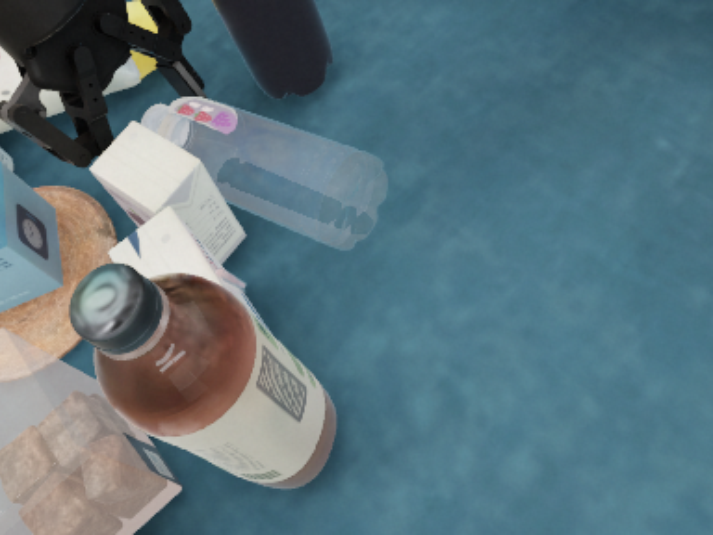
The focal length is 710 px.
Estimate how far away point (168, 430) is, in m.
0.271
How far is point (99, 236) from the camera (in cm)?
51.1
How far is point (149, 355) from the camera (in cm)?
25.5
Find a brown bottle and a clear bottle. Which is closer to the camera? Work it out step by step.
Brown bottle: pixel (201, 357), depth ≈ 26.0 cm
Clear bottle: pixel (299, 168), depth ≈ 41.3 cm
Compare the depths: 26.0 < 41.3
Closer to the camera: brown bottle
